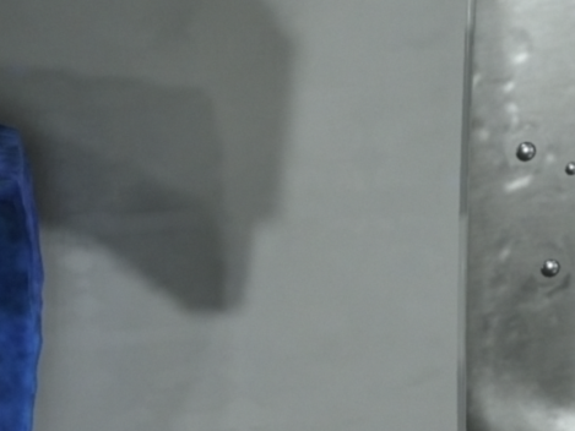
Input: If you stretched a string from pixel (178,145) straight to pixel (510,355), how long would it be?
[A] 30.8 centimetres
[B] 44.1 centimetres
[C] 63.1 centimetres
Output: A
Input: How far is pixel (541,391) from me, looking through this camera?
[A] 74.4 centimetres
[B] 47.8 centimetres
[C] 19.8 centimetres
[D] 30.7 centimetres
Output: B
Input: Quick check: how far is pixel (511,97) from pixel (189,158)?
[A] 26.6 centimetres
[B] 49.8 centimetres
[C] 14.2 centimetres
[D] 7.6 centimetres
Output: A
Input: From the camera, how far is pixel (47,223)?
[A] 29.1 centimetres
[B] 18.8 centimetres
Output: B
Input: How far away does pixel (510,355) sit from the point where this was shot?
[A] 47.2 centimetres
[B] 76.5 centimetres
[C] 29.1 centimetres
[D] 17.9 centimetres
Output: A
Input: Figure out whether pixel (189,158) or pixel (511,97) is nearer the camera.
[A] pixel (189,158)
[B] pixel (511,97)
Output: A
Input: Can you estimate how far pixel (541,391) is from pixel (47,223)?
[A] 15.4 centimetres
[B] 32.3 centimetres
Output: B
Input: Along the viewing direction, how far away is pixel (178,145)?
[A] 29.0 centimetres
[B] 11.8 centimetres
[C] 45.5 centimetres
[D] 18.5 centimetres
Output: D
